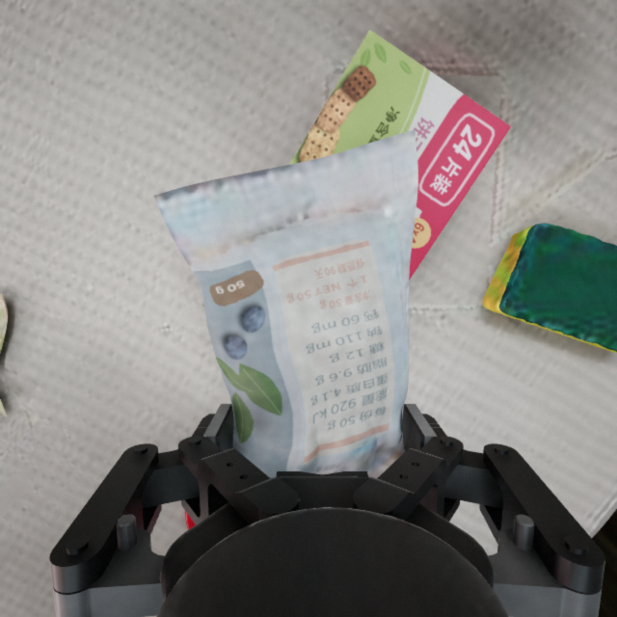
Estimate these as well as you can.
<question>Checking: how far is the spot at pixel [335, 147] from my camera right now?</question>
<answer>0.227m</answer>
<question>Distance of the spot at pixel [13, 440] from camera < 0.2m? Return a boolean.</question>
<answer>false</answer>
<question>Which one is farther, camera-wise: the spot at pixel [245, 263] or the spot at pixel [515, 550]?</question>
<answer>the spot at pixel [245, 263]</answer>
<question>Camera distance of the spot at pixel [88, 170]?</question>
<answer>0.280m</answer>
<question>Find the depth of the spot at pixel [130, 379].</question>
<answer>0.301m</answer>
<question>is the spot at pixel [122, 246] closer than 0.46m to the camera
Return a boolean.</question>
<answer>true</answer>
<question>Estimate how far the spot at pixel [245, 263] lies from the spot at pixel [515, 550] in the physical scene.</question>
<answer>0.142m</answer>
